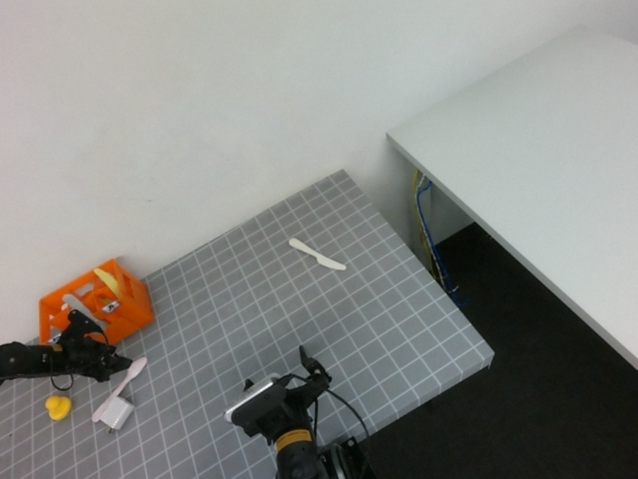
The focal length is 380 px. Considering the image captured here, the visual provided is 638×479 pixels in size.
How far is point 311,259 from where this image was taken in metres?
0.933

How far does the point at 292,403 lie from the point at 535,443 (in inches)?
42.47

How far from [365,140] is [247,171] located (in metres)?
0.352

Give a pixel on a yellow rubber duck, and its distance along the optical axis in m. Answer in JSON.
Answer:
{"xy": [62, 408], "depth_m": 0.846}

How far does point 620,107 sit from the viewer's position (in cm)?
93.8

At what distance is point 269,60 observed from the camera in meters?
0.802

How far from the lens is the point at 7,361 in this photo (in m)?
0.603

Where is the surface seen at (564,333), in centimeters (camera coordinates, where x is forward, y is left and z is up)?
(137.6, -89.0, -33.9)

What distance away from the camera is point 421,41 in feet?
3.094

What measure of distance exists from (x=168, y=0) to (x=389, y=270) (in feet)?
2.207

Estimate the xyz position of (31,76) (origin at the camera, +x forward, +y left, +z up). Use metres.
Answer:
(0.637, 0.483, 0.274)

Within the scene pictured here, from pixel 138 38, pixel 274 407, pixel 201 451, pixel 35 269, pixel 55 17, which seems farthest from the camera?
pixel 35 269

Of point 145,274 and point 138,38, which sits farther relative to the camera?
point 145,274

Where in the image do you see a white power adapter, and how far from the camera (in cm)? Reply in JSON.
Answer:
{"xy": [118, 404], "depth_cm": 80.9}

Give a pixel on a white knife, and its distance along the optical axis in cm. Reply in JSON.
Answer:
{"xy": [328, 264], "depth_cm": 91.0}

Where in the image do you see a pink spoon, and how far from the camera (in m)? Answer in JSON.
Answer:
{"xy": [136, 365], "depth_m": 0.871}

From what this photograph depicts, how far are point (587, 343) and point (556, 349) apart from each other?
4.19 inches

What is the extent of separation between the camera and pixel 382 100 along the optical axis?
1.011 m

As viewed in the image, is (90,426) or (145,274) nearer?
(90,426)

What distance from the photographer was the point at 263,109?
87.2 centimetres

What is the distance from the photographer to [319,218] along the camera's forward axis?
1.003 m
